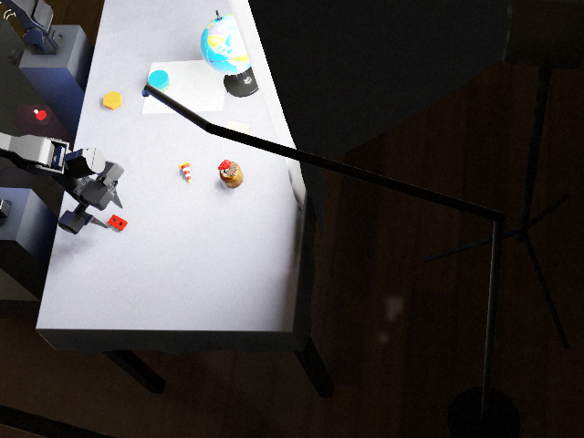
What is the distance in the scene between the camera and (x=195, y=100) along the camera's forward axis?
7.106ft

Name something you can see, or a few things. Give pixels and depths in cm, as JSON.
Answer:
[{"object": "blue round block", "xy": [155, 78], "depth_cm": 216.6}]

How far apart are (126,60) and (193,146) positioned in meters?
0.34

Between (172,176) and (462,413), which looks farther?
(462,413)

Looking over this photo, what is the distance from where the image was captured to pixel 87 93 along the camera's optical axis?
2.24m

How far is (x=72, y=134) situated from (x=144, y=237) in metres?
0.74

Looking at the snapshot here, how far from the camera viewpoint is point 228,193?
2031 millimetres

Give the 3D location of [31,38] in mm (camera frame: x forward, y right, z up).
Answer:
(2242, -671, 464)

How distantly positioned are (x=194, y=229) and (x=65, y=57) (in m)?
0.66

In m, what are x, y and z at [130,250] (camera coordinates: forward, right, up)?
(2.011, -0.374, -0.073)

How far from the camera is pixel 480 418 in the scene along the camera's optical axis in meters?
2.42

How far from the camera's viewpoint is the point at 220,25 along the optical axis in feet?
6.50

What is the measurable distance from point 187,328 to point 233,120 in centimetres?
53.2

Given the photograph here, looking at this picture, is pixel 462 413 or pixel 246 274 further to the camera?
pixel 462 413

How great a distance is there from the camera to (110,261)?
2007 mm

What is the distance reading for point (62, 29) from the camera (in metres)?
2.35

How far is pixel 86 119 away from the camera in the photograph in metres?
2.20
